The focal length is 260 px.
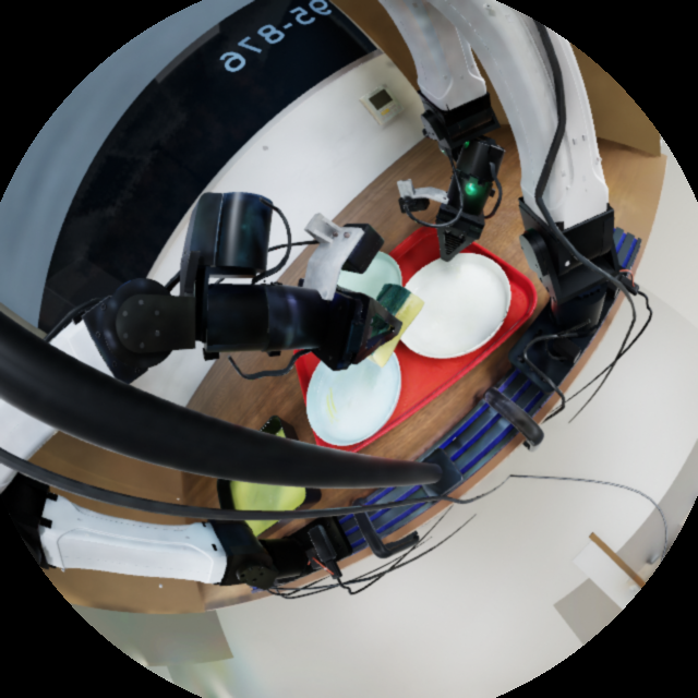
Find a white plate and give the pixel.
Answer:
[465,316]

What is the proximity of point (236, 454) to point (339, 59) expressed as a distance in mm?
1054

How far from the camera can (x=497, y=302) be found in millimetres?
317

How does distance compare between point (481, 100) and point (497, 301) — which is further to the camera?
point (497, 301)

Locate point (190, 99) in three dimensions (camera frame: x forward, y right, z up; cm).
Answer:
(39.9, -45.8, 71.9)

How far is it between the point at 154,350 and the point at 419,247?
1.567 ft

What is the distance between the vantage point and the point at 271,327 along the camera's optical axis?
0.635ft

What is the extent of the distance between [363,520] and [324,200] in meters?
0.847

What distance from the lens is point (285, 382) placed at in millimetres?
561

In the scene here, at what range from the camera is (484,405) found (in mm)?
277

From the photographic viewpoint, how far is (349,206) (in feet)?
2.522

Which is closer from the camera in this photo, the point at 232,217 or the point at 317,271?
the point at 232,217

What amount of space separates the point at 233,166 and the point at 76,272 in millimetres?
643

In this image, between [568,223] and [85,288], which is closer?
[568,223]

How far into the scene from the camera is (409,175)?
0.640 metres

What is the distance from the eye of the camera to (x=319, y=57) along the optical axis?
44.5 centimetres

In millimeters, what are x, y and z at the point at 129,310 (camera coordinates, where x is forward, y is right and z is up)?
(117, -132, 23)

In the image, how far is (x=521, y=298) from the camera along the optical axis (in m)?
0.304

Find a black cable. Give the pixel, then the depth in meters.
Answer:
(228, 515), 0.089 meters
